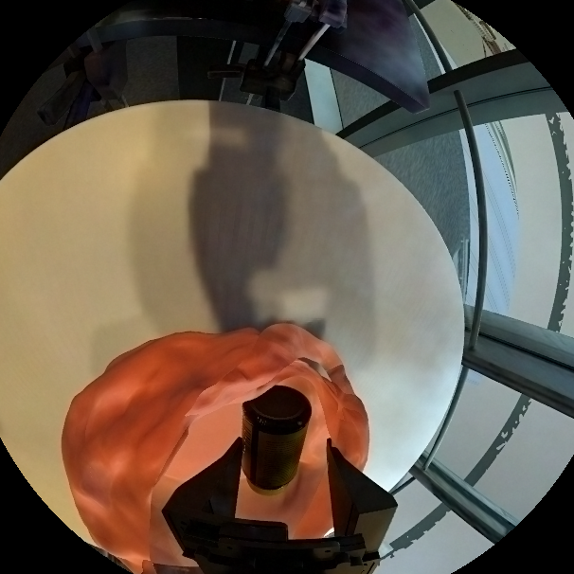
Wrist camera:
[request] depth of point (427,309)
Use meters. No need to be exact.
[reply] 0.23 meters
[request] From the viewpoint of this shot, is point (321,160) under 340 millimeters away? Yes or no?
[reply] yes
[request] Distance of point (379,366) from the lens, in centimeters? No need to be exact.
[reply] 22 centimeters
